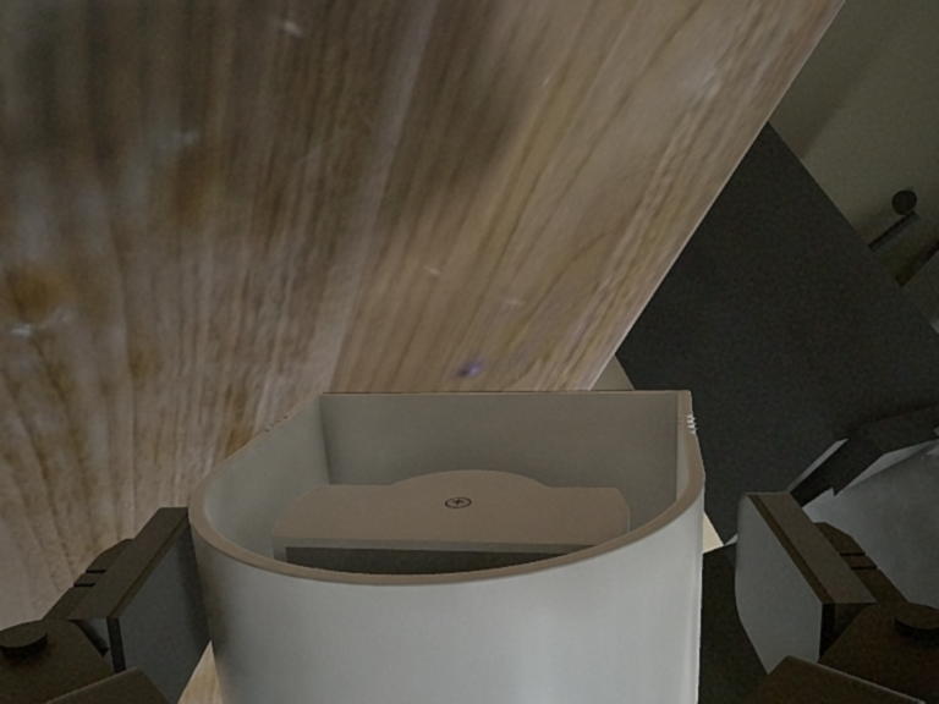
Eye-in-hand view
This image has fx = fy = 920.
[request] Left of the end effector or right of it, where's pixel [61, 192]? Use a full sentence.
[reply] Compared with the jaws, pixel [61, 192] is off to the left.
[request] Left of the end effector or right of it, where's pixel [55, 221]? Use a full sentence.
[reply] Compared with the jaws, pixel [55, 221] is off to the left.
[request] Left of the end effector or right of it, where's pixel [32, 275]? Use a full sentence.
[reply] Compared with the jaws, pixel [32, 275] is off to the left.
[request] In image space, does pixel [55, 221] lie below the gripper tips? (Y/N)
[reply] N.
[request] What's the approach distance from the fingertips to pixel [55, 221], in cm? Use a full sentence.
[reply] To be level with pixel [55, 221], the gripper must still advance 3.9 cm.
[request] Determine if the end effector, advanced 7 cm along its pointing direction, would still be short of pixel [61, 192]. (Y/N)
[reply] N
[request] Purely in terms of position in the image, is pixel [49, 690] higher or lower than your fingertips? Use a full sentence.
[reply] In the image, pixel [49, 690] appears lower than the fingertips.
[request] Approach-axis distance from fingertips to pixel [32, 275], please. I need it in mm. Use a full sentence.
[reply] Ignoring sideways offset, pixel [32, 275] is ahead of the fingertips along the gripper's pointing direction by 45 mm.
